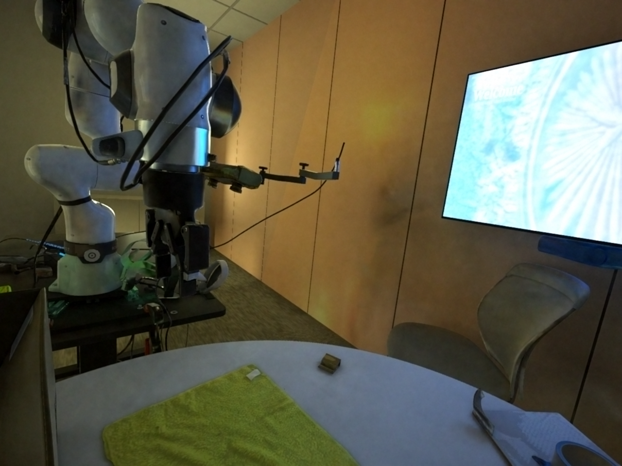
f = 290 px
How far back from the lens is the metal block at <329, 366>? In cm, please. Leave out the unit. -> 73.9
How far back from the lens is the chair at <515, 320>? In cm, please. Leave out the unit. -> 117.0
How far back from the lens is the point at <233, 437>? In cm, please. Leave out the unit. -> 51.5
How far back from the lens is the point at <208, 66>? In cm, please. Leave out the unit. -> 35.5
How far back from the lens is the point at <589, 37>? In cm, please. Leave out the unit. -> 113.3
